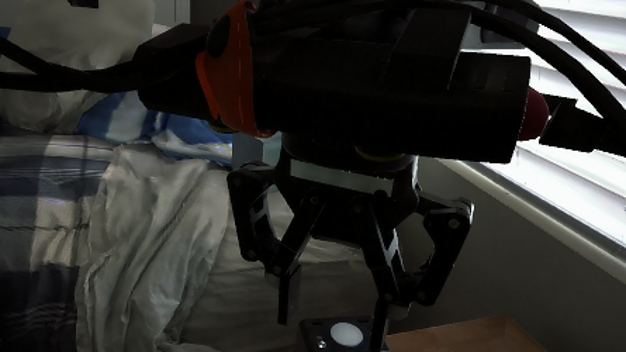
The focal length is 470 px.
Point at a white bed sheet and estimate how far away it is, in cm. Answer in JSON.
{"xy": [184, 210], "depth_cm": 79.5}
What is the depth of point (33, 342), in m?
0.687
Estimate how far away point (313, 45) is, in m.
0.165
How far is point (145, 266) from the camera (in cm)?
71.9
